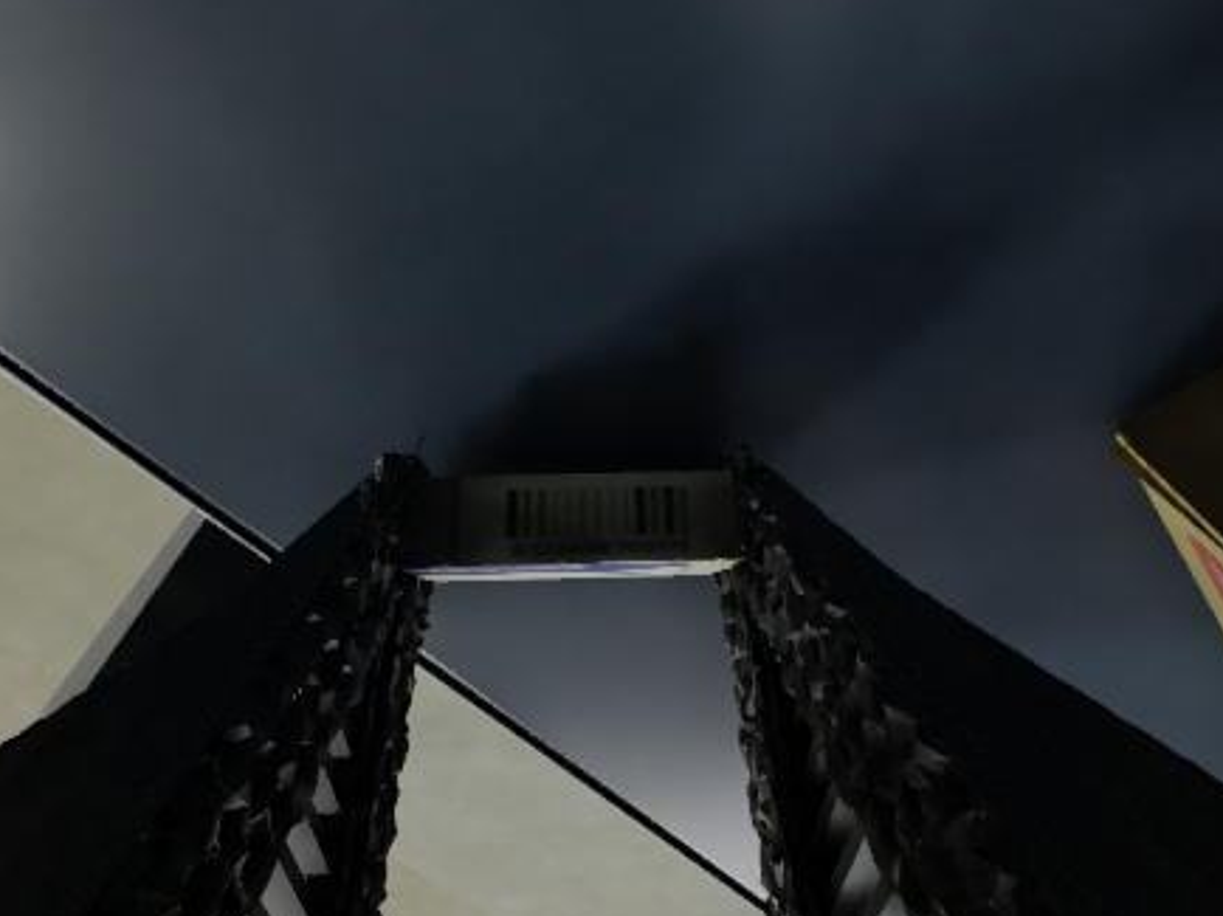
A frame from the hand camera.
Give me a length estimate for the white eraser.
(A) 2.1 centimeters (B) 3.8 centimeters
B
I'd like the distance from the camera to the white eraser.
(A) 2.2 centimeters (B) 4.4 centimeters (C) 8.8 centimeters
C
